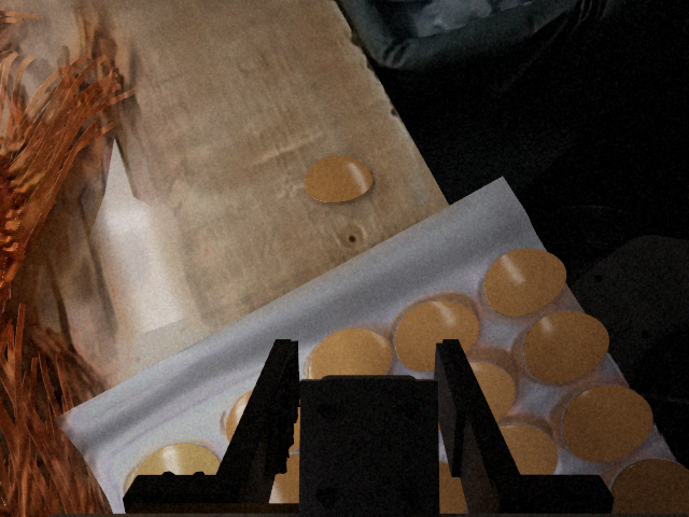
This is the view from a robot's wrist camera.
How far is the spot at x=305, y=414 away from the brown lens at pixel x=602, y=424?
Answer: roughly 8.5 inches
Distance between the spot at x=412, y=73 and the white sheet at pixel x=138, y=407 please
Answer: roughly 12.0 inches
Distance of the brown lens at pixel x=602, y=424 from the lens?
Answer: roughly 9.4 inches
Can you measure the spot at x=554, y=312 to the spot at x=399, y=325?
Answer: roughly 3.5 inches
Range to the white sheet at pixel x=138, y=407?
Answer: roughly 10.0 inches
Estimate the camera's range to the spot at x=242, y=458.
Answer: roughly 5.0 inches
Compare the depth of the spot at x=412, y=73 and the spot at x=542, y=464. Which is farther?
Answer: the spot at x=412, y=73
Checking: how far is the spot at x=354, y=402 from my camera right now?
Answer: roughly 3.5 inches
